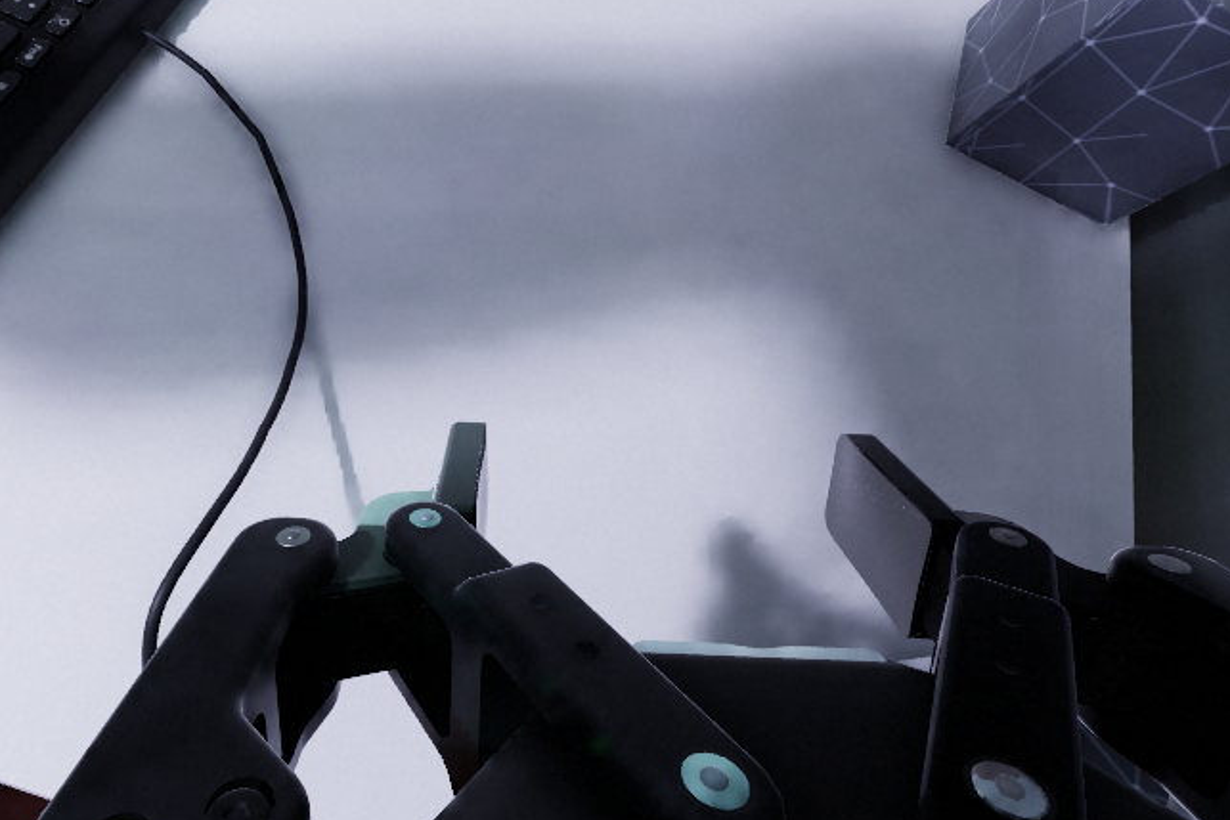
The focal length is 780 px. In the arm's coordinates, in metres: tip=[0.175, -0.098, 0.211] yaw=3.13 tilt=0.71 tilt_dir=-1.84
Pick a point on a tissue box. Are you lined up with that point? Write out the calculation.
Tissue box: at (1118, 4)
Going straight down, the gripper lands at: (496, 537)
Error right in the picture ≈ 0.252 m
Error up in the picture ≈ 0.237 m
Picture right, in the arm's axes = (cos(yaw), sin(yaw)) = (cos(3.13), sin(3.13)) = (-1.000, 0.012)
Picture up, in the arm's axes = (-sin(yaw), cos(yaw)) = (-0.012, -1.000)
Move = error right × picture right + error up × picture up = 0.252 × (-1.000, 0.012) + 0.237 × (-0.012, -1.000) = (-0.255, -0.234) m
Target = tip + move = (0.175, -0.098) + (-0.255, -0.234) = (-0.080, -0.332) m
Distance to move = √((-0.255)² + (-0.234)²) = 0.346 m
Lined up (within 0.02 m)? 0.346 ≥ 0.02, so no
